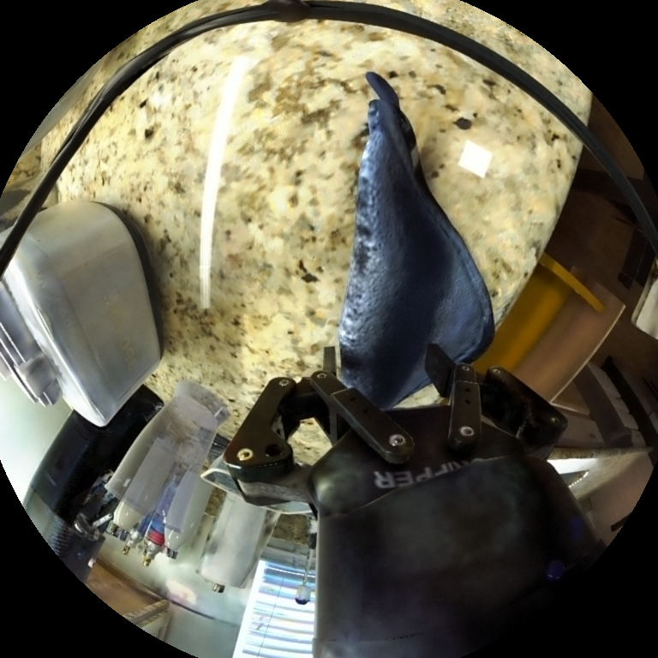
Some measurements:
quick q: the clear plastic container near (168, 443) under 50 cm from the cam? yes
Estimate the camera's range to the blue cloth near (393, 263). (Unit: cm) 12.1
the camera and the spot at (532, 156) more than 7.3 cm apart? yes
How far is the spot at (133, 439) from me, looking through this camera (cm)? 32.8
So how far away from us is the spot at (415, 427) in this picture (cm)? 8.3
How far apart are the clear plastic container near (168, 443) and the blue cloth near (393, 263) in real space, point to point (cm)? 27.9
